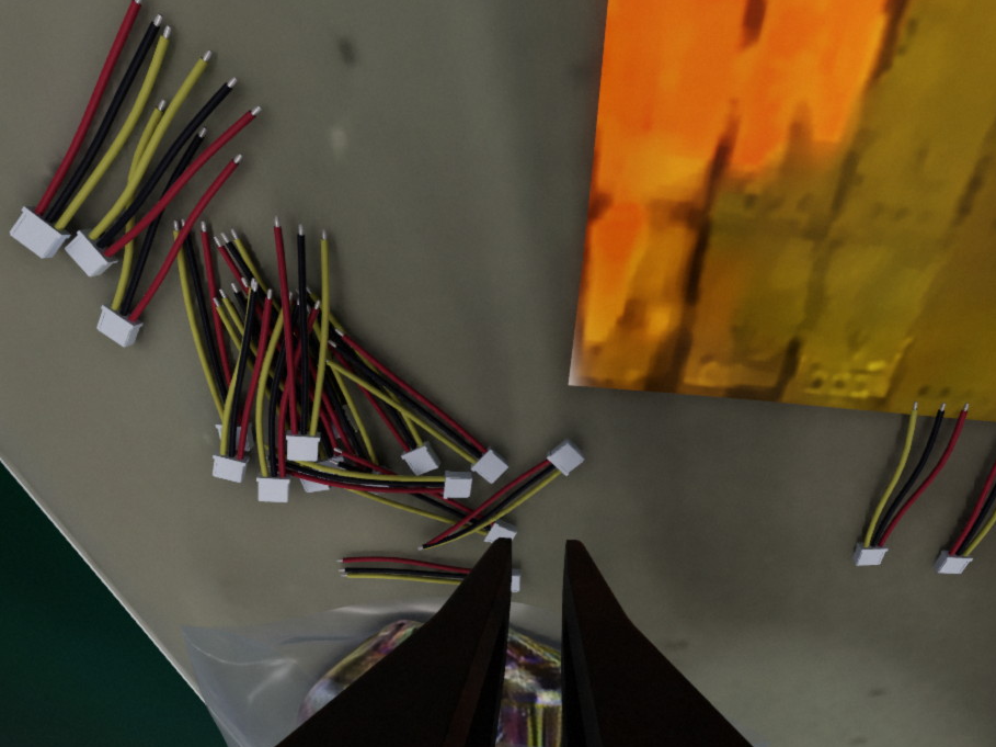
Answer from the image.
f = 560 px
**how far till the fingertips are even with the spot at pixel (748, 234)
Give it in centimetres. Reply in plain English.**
Roughly 2.5 cm ahead of the tips.

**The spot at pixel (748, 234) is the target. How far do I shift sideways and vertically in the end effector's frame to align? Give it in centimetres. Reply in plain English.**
It's 4.0 cm to the right and 6.0 cm up.

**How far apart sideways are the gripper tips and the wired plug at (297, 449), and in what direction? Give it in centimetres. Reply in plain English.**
5.4 cm to the left, roughly.

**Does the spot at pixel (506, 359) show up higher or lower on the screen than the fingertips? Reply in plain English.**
The spot at pixel (506, 359) is higher in the 2D image.

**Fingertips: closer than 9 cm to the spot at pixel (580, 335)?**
Yes.

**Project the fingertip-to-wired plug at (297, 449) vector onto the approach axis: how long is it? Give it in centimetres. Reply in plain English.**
It's 1.8 cm.

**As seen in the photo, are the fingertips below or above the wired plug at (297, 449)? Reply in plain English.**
In the photo, the fingertips are below the wired plug at (297, 449).

